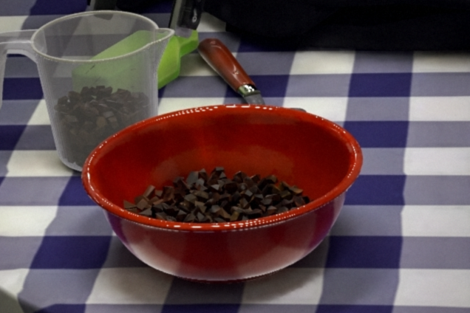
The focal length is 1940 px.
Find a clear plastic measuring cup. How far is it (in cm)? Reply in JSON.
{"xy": [77, 49], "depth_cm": 128.5}
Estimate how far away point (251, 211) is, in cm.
114.8
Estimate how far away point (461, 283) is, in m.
1.095
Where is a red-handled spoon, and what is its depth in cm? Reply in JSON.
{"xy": [214, 56], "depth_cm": 139.1}
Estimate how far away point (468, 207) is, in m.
1.177
